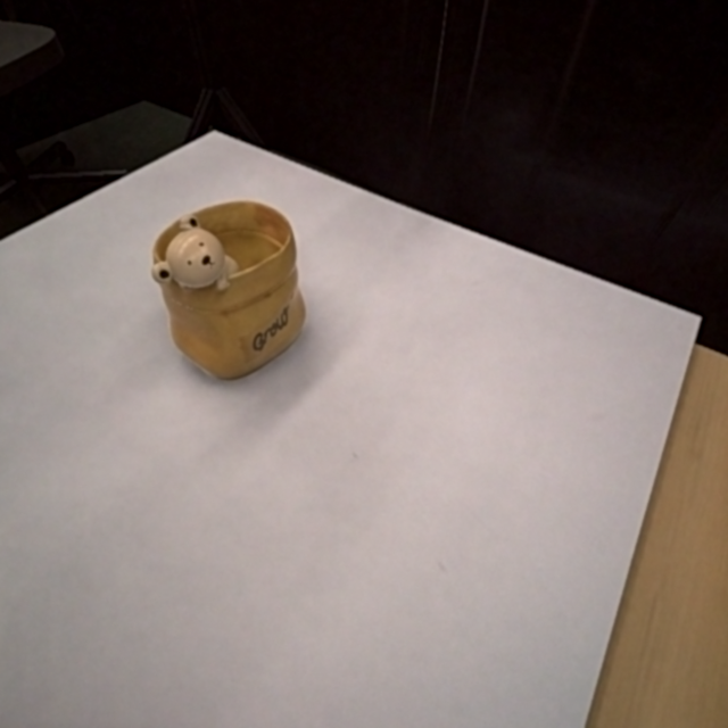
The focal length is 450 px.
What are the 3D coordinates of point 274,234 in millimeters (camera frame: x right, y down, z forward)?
(-55, -79, 275)

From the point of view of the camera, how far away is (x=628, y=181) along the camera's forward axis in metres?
1.119

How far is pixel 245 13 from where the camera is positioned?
1.527m

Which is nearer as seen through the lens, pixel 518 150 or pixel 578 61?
pixel 578 61

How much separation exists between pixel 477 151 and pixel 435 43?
312 millimetres

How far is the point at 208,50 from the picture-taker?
125.9 cm

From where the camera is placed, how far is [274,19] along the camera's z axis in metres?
1.494

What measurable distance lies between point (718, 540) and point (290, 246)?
11.33 inches

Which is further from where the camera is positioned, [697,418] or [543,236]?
[543,236]

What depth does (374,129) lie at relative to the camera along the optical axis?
1.512 m

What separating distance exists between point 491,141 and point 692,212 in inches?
21.93

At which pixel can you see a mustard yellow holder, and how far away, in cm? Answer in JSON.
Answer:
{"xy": [211, 312], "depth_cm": 23.7}

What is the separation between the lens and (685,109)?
38.87 inches

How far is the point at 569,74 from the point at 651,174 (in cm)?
31.1

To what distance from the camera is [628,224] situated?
116.4 cm

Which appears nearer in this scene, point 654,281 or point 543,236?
point 654,281

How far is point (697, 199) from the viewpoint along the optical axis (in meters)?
0.997

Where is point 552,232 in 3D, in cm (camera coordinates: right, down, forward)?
(54.4, -38.0, 129.2)
